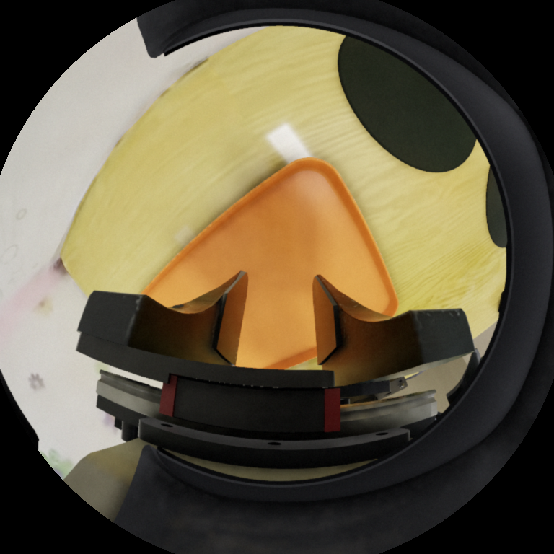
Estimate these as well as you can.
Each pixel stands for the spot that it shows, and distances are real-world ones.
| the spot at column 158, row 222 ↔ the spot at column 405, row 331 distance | 0.224 m |
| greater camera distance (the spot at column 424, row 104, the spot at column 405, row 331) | the spot at column 424, row 104 |
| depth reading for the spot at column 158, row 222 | 0.185 m |
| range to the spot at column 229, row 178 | 0.164 m |
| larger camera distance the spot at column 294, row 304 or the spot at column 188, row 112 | the spot at column 294, row 304 |
